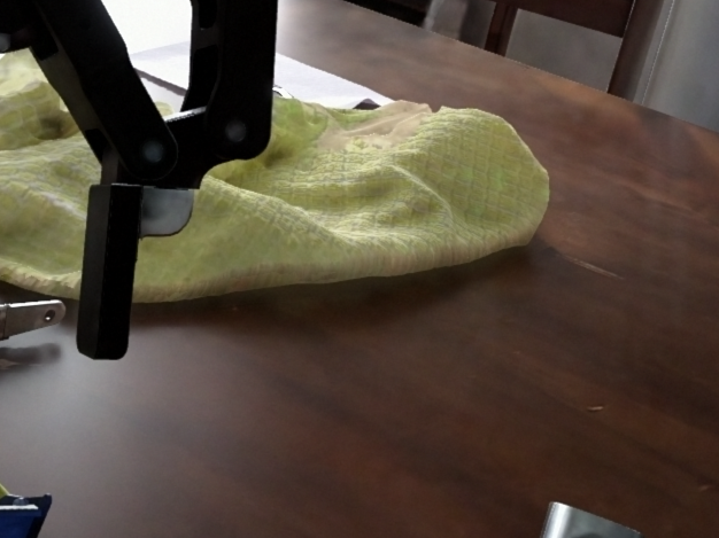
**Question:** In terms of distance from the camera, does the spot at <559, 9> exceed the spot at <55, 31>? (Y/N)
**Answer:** Y.

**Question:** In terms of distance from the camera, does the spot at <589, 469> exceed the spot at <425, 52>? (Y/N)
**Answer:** N.

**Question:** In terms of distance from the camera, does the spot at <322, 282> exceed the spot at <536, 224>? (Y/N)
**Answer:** N.

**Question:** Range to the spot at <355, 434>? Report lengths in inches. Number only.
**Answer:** 21

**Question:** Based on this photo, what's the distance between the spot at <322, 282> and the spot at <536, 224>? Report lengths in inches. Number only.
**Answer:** 6

